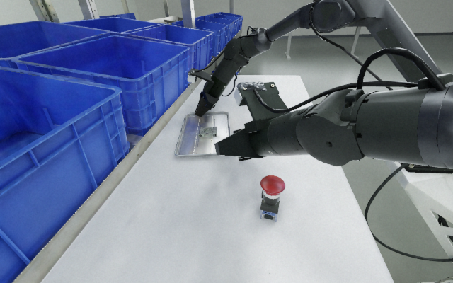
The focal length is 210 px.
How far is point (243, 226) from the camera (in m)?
0.351
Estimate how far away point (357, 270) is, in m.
0.288
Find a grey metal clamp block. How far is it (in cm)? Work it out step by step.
Position in the image: (202, 129)
Opposite edges: (199, 131), (217, 131)
Apparent size = 217 - 199 = 18 px
Actual size ≈ 5.2 cm
Depth = focal length · actual size / apparent size = 210 · 5.2 / 18 = 60.7 cm
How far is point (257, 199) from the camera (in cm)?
39.7
